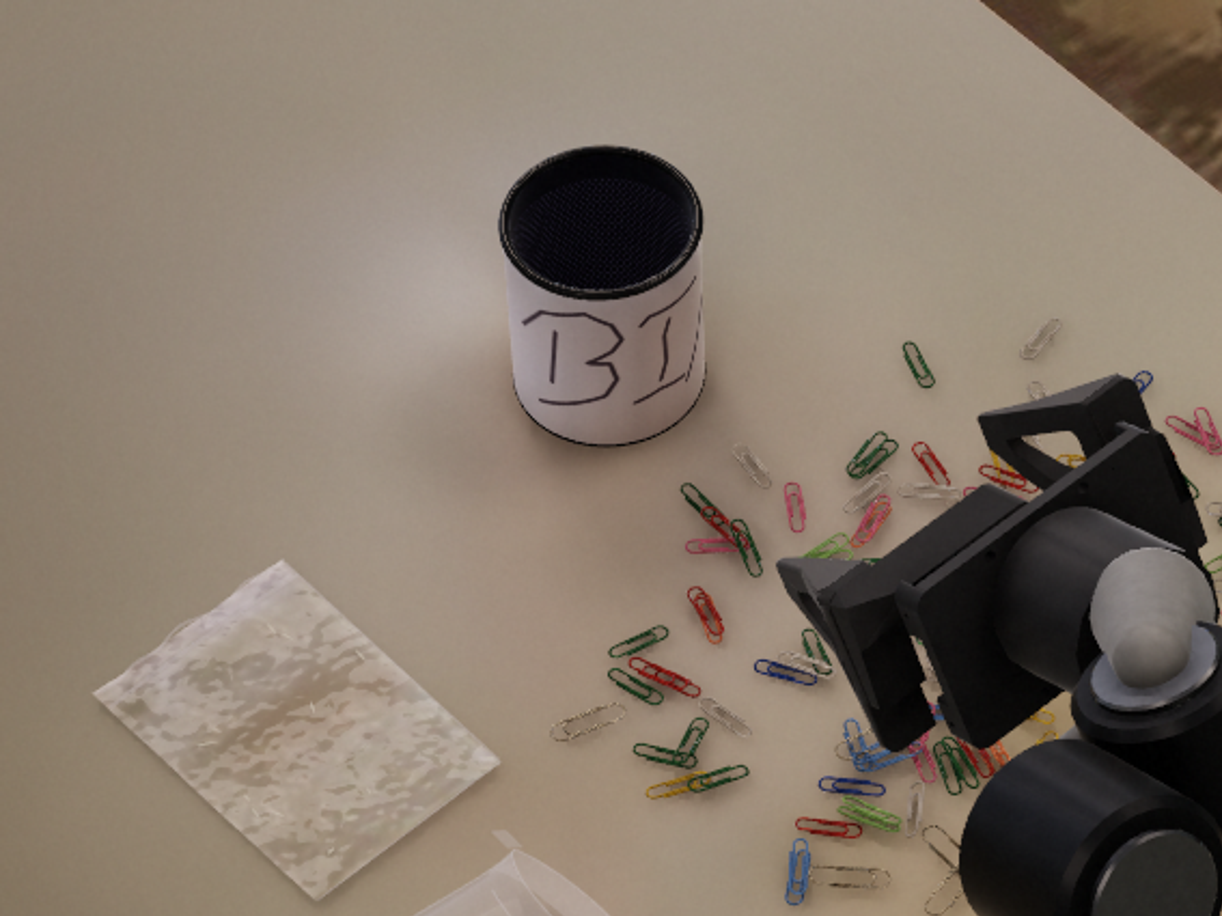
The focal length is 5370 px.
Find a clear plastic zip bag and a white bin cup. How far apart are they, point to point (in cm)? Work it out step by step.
Clear plastic zip bag: pixel (330, 740), depth ~ 218.4 cm
White bin cup: pixel (570, 246), depth ~ 229.5 cm
Gap in the image plane ~ 22.7 cm
Depth gap = 229.5 - 218.4 = 11.1 cm
Total distance = sqrt(gap in the image plane**2 + depth gap**2) = sqrt(22.7**2 + 11.1**2) = 25.3 cm
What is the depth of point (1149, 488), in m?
1.745
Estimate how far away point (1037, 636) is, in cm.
170.5
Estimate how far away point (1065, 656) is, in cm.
169.4
